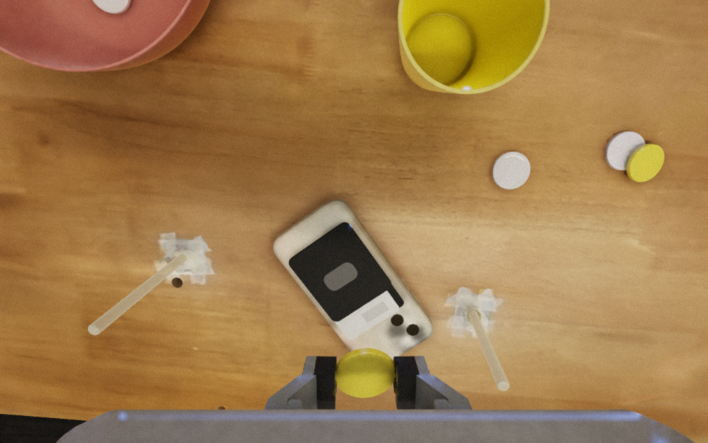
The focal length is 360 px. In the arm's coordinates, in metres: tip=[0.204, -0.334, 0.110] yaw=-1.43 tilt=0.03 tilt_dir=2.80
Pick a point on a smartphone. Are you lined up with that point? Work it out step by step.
Smartphone: at (346, 262)
Where the gripper would land: (362, 277)
Gap right in the picture ≈ -0.012 m
Gap up in the picture ≈ 0.012 m
Picture right, in the arm's axes = (cos(yaw), sin(yaw)) = (cos(-1.43), sin(-1.43)) = (0.140, -0.990)
Picture up, in the arm's axes = (-sin(yaw), cos(yaw)) = (0.990, 0.140)
Move = gap right * picture right + gap up * picture up = -0.012 * (0.140, -0.990) + 0.012 * (0.990, 0.140) = (0.010, 0.014) m
Goal = tip + move = (0.204, -0.334) + (0.010, 0.014) = (0.214, -0.320) m
Length of the move = sqrt(0.010^2 + 0.014^2) = 0.017 m
Lined up (within 0.02 m)? 0.017 < 0.02, so yes
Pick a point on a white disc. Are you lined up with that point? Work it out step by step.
White disc: at (629, 145)
Where the gripper would land: (362, 277)
Gap right in the picture ≈ 0.205 m
Gap up in the picture ≈ 0.104 m
Picture right, in the arm's axes = (cos(yaw), sin(yaw)) = (cos(-1.43), sin(-1.43)) = (0.140, -0.990)
Picture up, in the arm's axes = (-sin(yaw), cos(yaw)) = (0.990, 0.140)
Move = gap right * picture right + gap up * picture up = 0.205 * (0.140, -0.990) + 0.104 * (0.990, 0.140) = (0.132, -0.188) m
Goal = tip + move = (0.204, -0.334) + (0.132, -0.188) = (0.336, -0.522) m
Length of the move = sqrt(0.132^2 + (-0.188)^2) = 0.230 m
Lined up (within 0.02 m)? 0.230 >= 0.02, so no
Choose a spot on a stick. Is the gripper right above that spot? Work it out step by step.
Stick: at (495, 365)
Where the gripper would land: (362, 277)
Gap right in the picture ≈ 0.086 m
Gap up in the picture ≈ -0.034 m
Picture right, in the arm's axes = (cos(yaw), sin(yaw)) = (cos(-1.43), sin(-1.43)) = (0.140, -0.990)
Picture up, in the arm's axes = (-sin(yaw), cos(yaw)) = (0.990, 0.140)
Move = gap right * picture right + gap up * picture up = 0.086 * (0.140, -0.990) + (-0.034) * (0.990, 0.140) = (-0.022, -0.090) m
Goal = tip + move = (0.204, -0.334) + (-0.022, -0.090) = (0.182, -0.424) m
Length of the move = sqrt((-0.022)^2 + (-0.090)^2) = 0.093 m
Lined up (within 0.02 m)? 0.093 >= 0.02, so no
